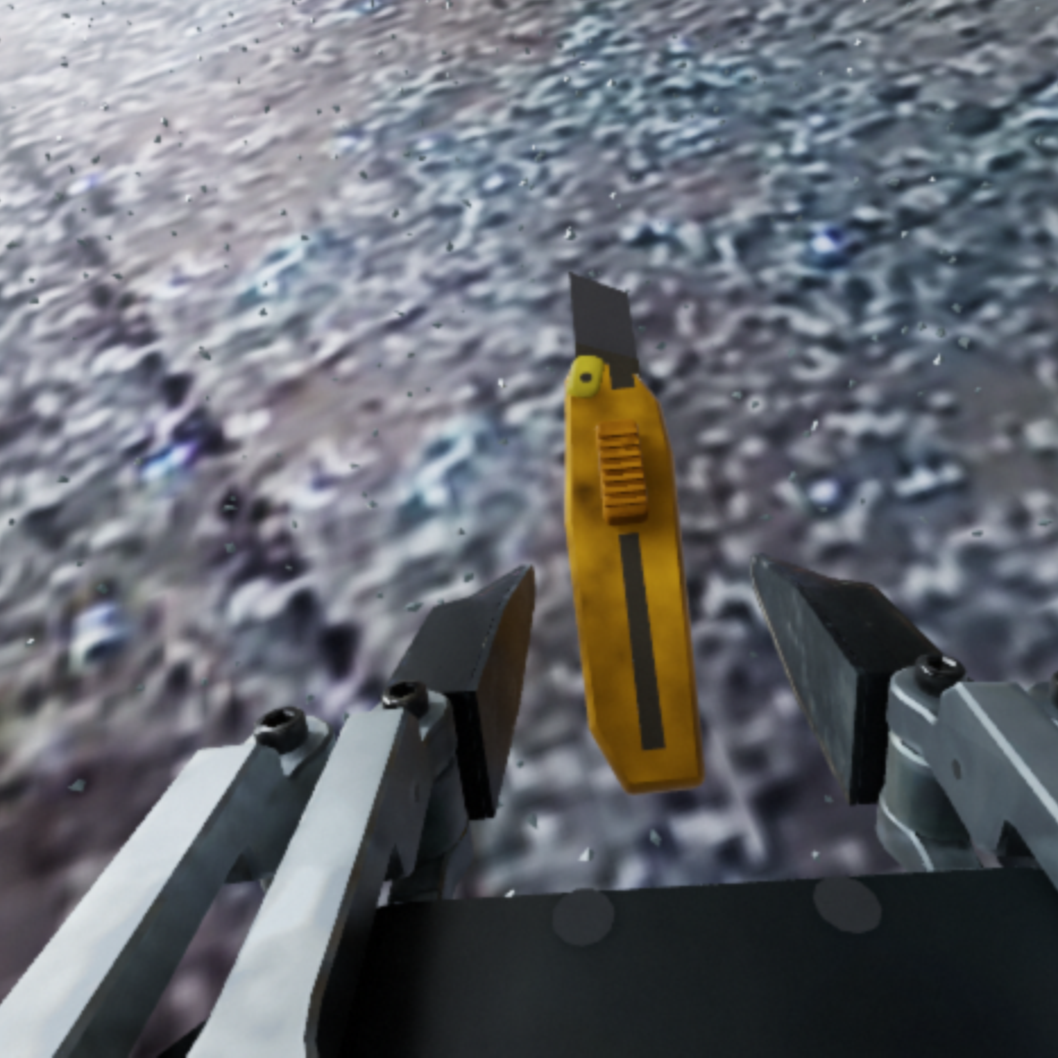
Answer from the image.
Find the true width of the yellow utility knife. (Unit: m)
0.025

